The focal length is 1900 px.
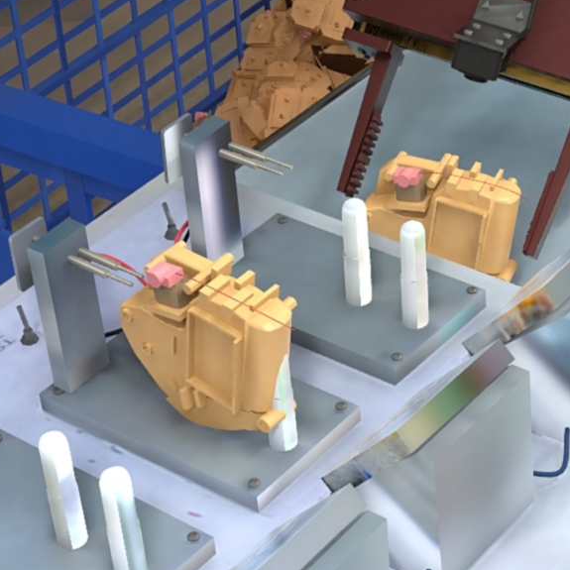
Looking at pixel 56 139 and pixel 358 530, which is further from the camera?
pixel 56 139

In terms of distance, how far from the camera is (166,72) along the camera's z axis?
1958 mm

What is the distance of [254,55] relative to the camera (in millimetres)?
2031

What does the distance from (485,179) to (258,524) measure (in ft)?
0.866

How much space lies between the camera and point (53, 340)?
807mm

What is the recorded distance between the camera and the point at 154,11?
6.260ft

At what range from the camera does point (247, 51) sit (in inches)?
80.23

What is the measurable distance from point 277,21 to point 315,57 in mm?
66

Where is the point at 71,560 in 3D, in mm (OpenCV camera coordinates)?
(-82, 107, 737)

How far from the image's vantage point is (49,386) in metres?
0.842

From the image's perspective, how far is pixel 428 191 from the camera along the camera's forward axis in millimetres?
968

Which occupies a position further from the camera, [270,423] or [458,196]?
[458,196]

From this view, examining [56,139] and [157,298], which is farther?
[56,139]

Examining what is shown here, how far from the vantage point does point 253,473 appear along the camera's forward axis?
0.771 m

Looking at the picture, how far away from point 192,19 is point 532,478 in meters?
1.284

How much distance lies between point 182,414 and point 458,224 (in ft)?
0.720

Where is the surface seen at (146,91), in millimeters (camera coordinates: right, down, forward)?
(-141, -197, 1938)
